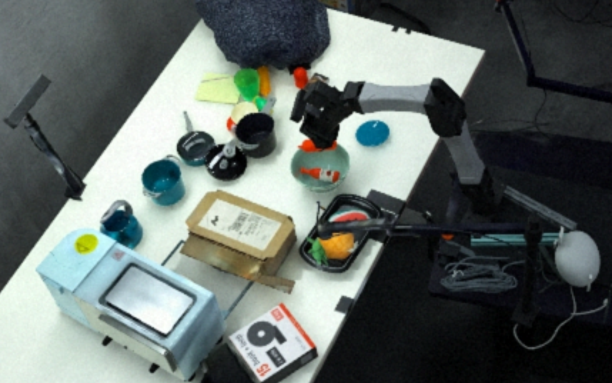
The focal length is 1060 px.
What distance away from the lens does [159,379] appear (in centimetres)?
272.1

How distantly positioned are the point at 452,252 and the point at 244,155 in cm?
68.1

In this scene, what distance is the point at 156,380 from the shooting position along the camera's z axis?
8.923 feet

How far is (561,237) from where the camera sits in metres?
2.71

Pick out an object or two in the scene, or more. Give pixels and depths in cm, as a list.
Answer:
- brown cardboard box (246, 226): 282.3 cm
- light blue toaster oven (87, 285): 267.1 cm
- dark blue cushion (290, 10): 327.6 cm

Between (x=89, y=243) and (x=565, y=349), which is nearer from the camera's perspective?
(x=89, y=243)

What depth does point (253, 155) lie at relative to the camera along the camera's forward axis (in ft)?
10.11

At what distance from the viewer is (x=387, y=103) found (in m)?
2.66

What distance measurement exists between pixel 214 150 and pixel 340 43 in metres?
0.56

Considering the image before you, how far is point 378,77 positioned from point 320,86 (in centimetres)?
54.3

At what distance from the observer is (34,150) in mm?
3283

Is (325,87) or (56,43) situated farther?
(56,43)

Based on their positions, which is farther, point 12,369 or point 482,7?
point 482,7

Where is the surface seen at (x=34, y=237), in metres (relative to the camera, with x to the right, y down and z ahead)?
(-0.873, 0.149, 3.444)

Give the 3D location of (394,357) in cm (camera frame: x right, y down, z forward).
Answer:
(29.4, 55.2, 352.6)

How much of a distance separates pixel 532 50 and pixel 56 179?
6.435ft

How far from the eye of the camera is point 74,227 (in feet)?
9.97

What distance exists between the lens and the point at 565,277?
2725mm
